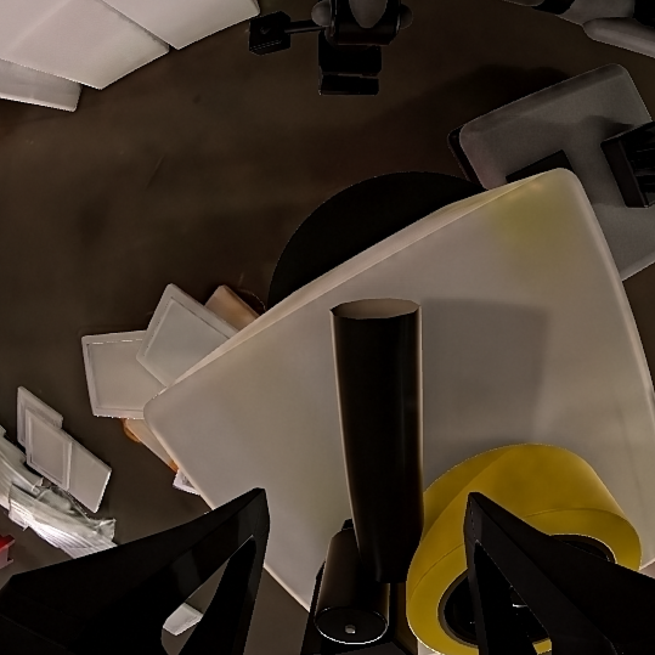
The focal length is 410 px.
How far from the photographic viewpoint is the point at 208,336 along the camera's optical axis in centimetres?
103.7

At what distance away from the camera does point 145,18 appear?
70.6cm

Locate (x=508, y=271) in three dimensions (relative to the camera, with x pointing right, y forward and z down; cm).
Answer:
(7.1, 15.1, -2.3)

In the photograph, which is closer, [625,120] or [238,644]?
[238,644]

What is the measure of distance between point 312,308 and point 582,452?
5.68 inches

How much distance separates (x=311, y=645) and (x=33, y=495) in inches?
72.23

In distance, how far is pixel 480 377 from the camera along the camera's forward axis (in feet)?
0.535

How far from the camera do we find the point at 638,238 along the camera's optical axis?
0.721m

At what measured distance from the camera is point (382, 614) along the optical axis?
13.9 centimetres

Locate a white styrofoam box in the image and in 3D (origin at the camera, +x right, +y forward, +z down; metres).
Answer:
(28,13), at (-0.604, 0.492, -0.612)

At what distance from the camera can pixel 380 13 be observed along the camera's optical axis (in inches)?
10.16

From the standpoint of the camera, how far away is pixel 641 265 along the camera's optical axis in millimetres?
739

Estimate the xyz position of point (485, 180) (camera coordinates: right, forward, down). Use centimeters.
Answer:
(32.1, 77.0, -30.7)

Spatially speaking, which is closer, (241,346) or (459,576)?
(459,576)

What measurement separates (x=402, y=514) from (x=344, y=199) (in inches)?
15.86

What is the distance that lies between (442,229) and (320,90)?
1.121ft

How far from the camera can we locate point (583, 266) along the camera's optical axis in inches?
5.71

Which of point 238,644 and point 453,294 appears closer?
point 238,644
